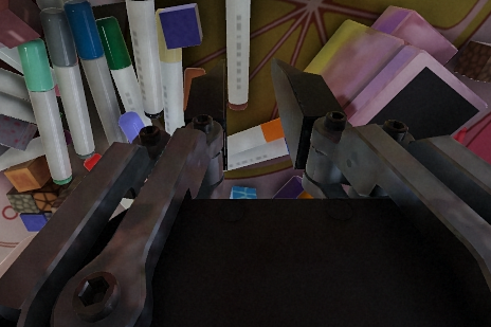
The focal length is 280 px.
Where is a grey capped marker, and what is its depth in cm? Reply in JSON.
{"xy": [68, 76], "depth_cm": 16.7}
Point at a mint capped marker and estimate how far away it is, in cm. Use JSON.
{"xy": [56, 158], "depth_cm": 19.4}
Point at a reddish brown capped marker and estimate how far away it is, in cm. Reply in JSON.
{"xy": [239, 92], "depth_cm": 18.1}
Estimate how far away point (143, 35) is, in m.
0.15
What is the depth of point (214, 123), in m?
0.07
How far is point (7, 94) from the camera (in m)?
0.18
